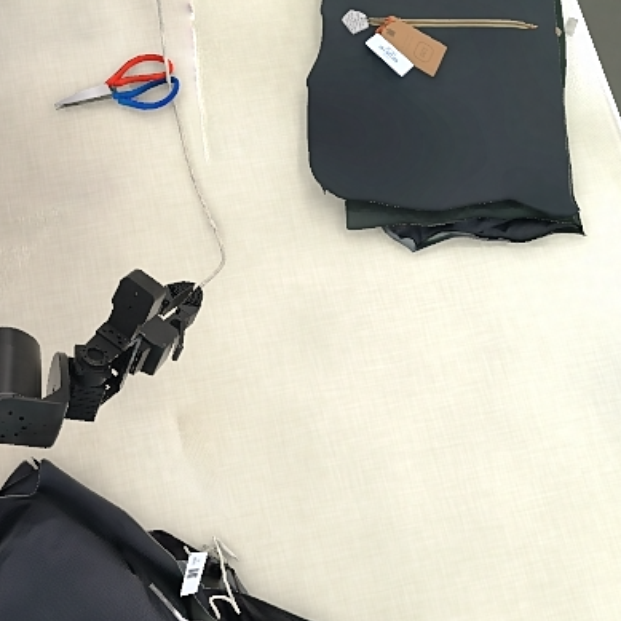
> What depth does the camera see point x=498, y=98 at?
1.66 metres.
> Tell me whether point x=93, y=403 is closer to the camera than point x=521, y=189.
Yep.
> what is distance of point x=328, y=109 to the camera
1.62 metres.
> Along the viewing direction, how far away is point x=150, y=284?
1.17 metres.
